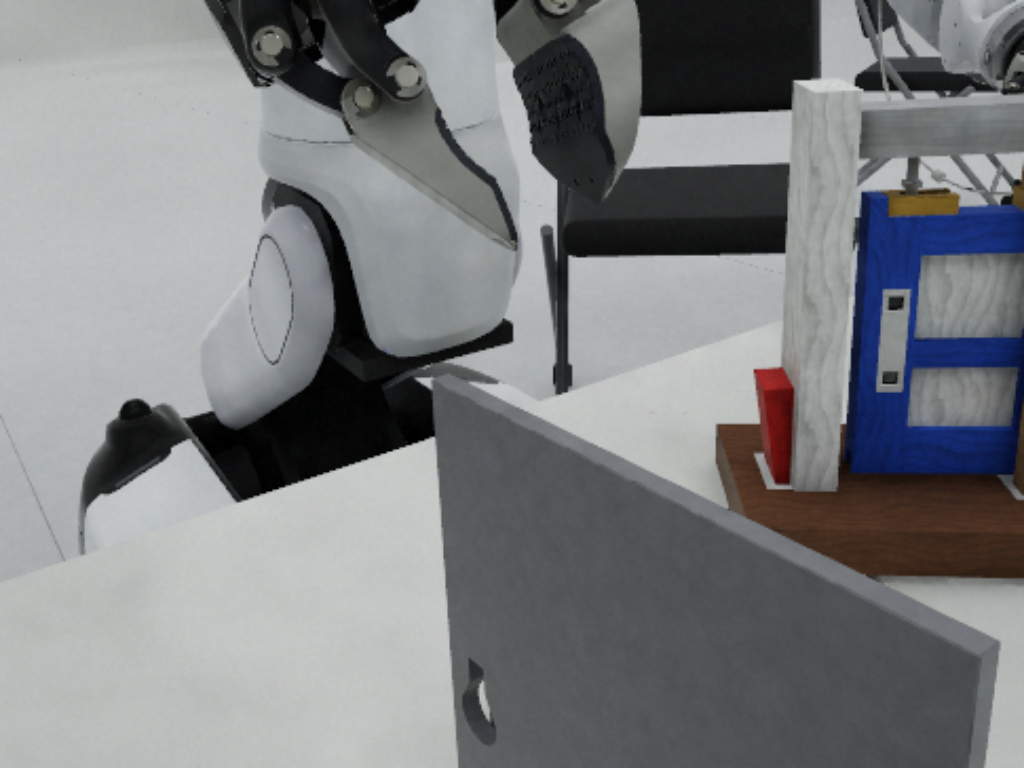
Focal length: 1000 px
How big is the wood-grain post at pixel column 820, row 222 along its longest side (cm)?
19.8
